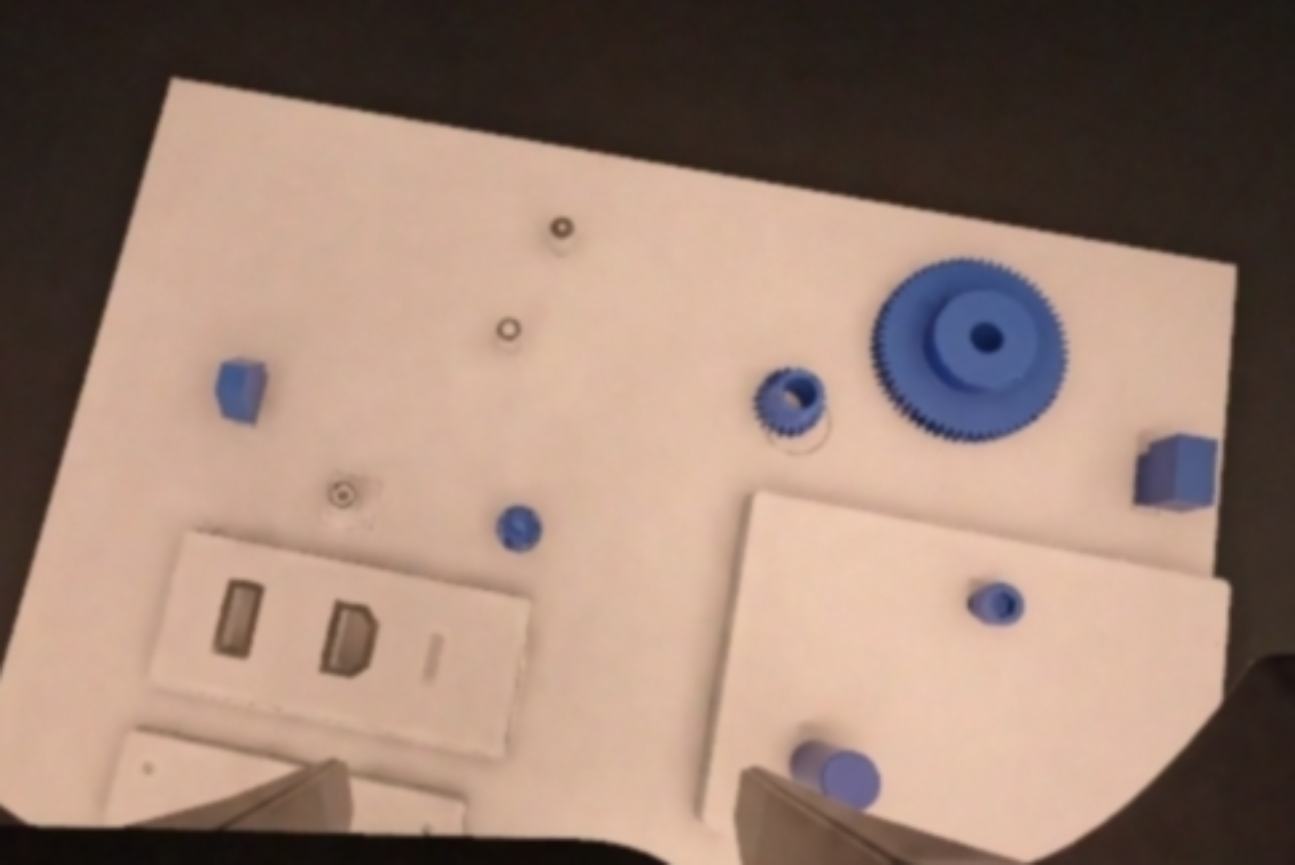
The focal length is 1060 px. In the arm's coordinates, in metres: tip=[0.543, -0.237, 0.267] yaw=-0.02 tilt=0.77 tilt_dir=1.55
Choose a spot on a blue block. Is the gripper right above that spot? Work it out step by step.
Blue block: at (1181, 469)
Going straight down, the gripper lands at: (539, 712)
Offset right in the picture ≈ 0.196 m
Offset up in the picture ≈ 0.079 m
Picture right, in the arm's axes = (cos(yaw), sin(yaw)) = (cos(-0.02), sin(-0.02)) = (1.000, -0.020)
Picture up, in the arm's axes = (-sin(yaw), cos(yaw)) = (0.020, 1.000)
Move = offset right · picture right + offset up · picture up = 0.196 · (1.000, -0.020) + 0.079 · (0.020, 1.000) = (0.198, 0.075) m
Goal = tip + move = (0.543, -0.237) + (0.198, 0.075) = (0.741, -0.162) m
Length of the move = √(0.198² + 0.075²) = 0.212 m
Lined up (within 0.02 m)? 0.212 ≥ 0.02, so no
